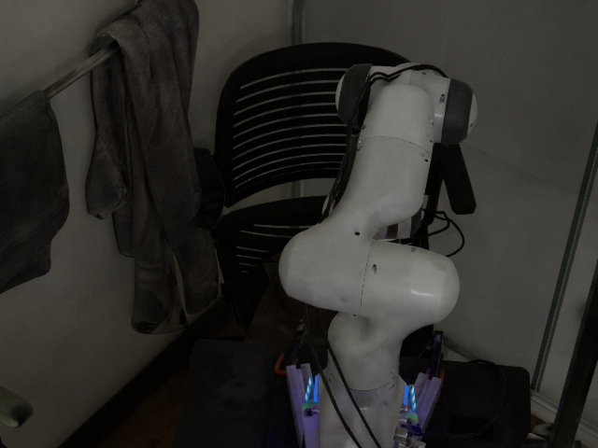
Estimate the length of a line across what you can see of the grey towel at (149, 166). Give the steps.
Real size ~ 21.2 cm
Endpoints: (87, 172), (196, 163)
Size in pixels = sqrt((196 - 87)**2 + (172 - 163)**2) = 109 px
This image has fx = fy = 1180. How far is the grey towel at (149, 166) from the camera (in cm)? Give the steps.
Distance from the camera = focal length * real size / size in pixels = 1180 * 21.2 / 109 = 229.5 cm
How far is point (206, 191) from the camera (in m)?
2.364
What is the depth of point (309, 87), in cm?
248.5
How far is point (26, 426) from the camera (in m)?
2.533
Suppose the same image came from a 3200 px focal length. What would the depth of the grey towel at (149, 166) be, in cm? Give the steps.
Distance from the camera = focal length * real size / size in pixels = 3200 * 21.2 / 109 = 622.4 cm
